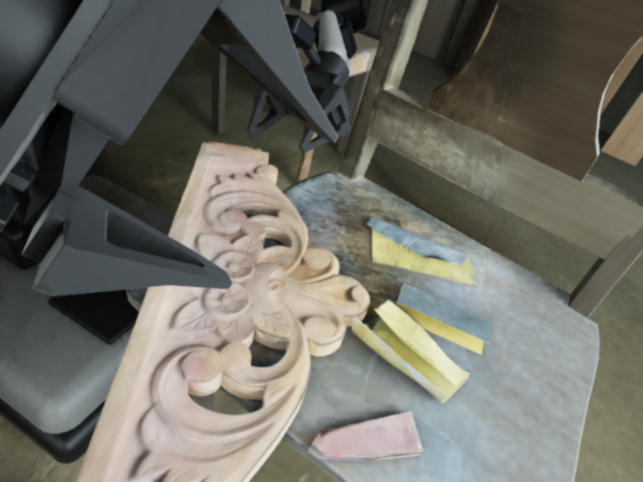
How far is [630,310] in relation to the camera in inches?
53.01

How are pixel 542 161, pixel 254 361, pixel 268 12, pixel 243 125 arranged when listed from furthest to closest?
pixel 243 125 → pixel 542 161 → pixel 254 361 → pixel 268 12

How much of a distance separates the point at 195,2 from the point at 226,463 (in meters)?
0.315

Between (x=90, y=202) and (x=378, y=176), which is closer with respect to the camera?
(x=90, y=202)

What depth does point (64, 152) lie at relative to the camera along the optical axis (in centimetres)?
16.4

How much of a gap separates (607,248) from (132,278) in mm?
556

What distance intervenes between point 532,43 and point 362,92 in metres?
1.144

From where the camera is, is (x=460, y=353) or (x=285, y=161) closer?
(x=460, y=353)

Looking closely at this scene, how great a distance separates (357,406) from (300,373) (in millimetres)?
68

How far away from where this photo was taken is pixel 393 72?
594mm

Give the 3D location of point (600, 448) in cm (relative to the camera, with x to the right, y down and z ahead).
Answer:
(64.4, 48.0, 94.9)

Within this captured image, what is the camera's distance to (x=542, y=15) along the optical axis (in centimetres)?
45.5

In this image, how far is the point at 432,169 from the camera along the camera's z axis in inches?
23.87

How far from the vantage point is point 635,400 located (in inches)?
42.33

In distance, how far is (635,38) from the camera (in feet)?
1.367

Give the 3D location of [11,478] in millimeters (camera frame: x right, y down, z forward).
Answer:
(-519, 397, 689)

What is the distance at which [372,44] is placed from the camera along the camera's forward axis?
1434mm
